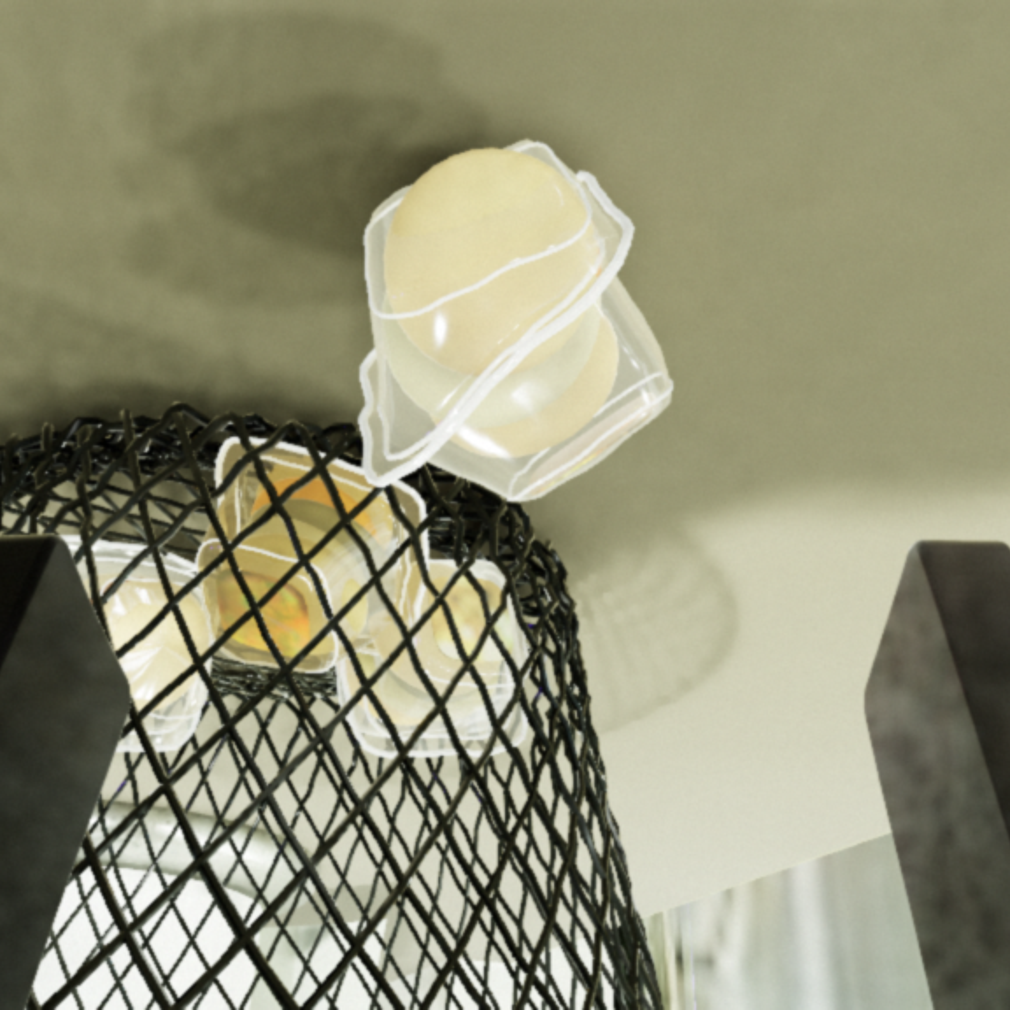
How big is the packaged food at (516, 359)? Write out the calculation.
Real size ≈ 4.3 cm
Endpoints: (512, 501), (524, 140)
Size in pixels = √((524 − 512)² + (501 − 140)²) = 361 px
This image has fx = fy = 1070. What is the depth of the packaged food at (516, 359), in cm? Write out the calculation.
Distance = focal length × real size / size in pixels = 1070 × 4.3 / 361 = 12.7 cm
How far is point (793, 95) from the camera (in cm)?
12.8
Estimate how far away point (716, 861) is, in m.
0.455
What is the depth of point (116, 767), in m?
0.346
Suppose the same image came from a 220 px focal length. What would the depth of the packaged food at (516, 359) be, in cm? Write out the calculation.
Distance = focal length × real size / size in pixels = 220 × 4.3 / 361 = 2.6 cm
